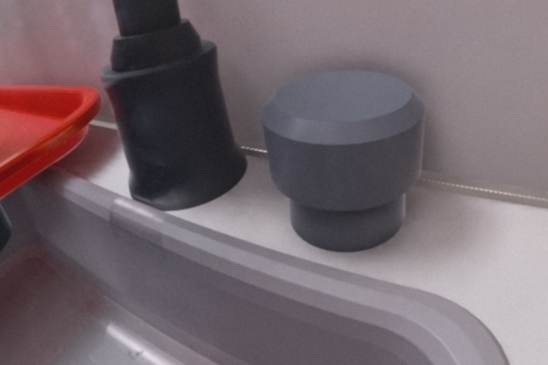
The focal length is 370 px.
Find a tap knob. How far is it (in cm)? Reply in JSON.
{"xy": [315, 158], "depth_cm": 9.1}
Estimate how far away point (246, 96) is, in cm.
16.0
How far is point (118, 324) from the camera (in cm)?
15.6
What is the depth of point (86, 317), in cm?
16.0
